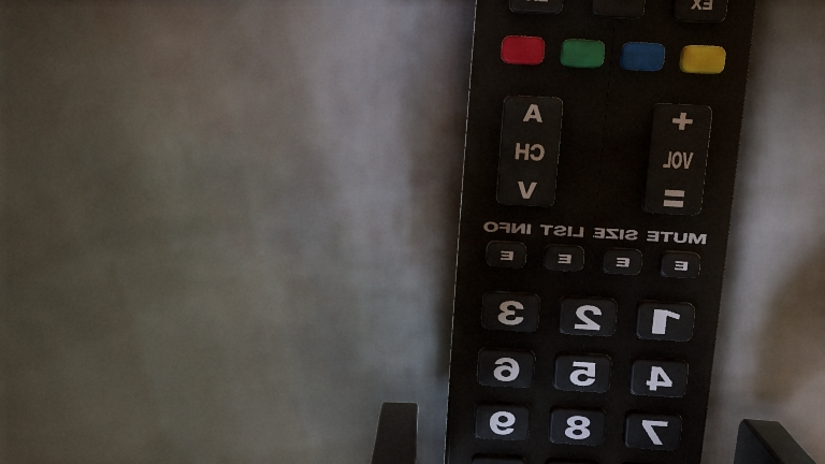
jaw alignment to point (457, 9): 23 millimetres left, 86 millimetres up
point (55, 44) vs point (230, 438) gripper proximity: point (230, 438)
